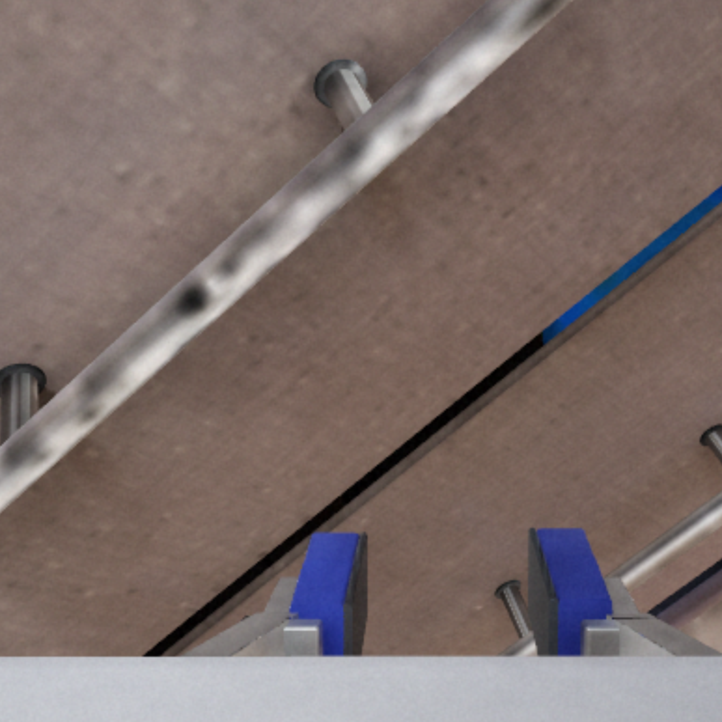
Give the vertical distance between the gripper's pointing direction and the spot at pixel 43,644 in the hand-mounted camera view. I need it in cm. 4.9 centimetres down
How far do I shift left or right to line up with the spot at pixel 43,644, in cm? 11.5 centimetres left
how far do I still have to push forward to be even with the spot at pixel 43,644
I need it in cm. 6.2 centimetres
